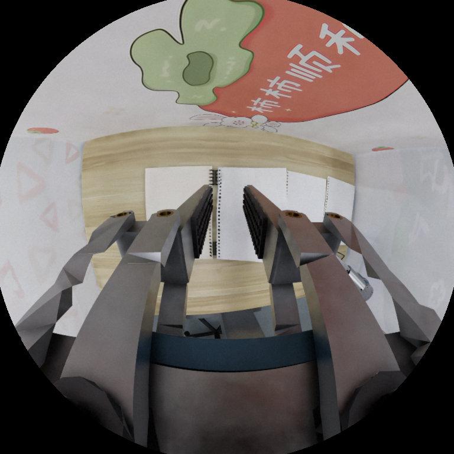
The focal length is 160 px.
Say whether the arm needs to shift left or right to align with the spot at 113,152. For the spot at 113,152, it's left.
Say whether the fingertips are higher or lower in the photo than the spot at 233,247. The fingertips are higher in the photo.
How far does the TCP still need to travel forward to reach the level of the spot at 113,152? Looks like 27.9 centimeters.
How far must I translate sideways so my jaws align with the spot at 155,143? Close to 19.6 centimeters to the left.
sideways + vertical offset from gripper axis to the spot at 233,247 Move 1.6 centimeters to the right and 19.6 centimeters down.
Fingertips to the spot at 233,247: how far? Roughly 30.9 centimeters.
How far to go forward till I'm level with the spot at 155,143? Approximately 30.5 centimeters.
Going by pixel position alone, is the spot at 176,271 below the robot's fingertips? Yes.
